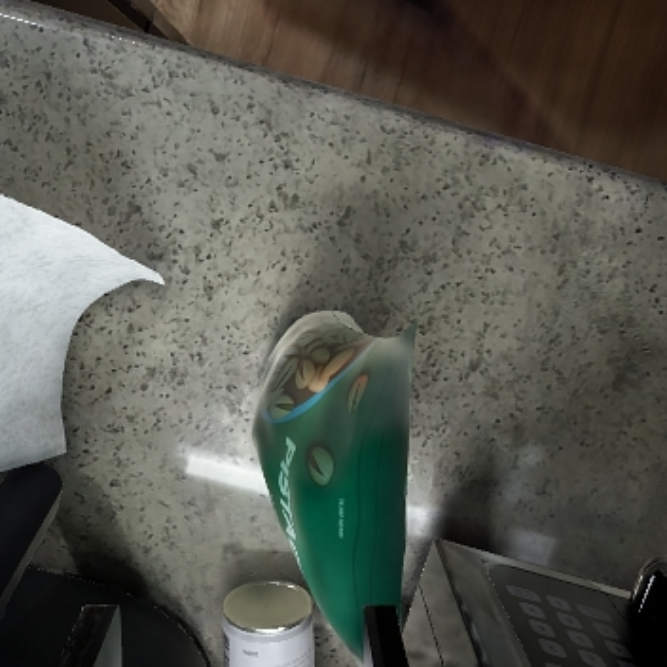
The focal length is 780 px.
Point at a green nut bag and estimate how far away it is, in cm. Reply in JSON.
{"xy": [351, 434], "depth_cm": 30.5}
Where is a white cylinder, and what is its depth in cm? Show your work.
Location: (275, 620)
Endpoints: (224, 646), (314, 643)
Size in the image = √((314 - 224)² + (646 - 643)²) = 90 px
Real size ≈ 5.1 cm
Depth = focal length × real size / size in the image = 780 × 5.1 / 90 = 44.2 cm
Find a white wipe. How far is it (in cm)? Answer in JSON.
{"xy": [6, 260], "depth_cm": 35.0}
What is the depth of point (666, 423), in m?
0.464
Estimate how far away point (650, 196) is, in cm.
44.8
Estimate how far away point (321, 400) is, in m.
0.336
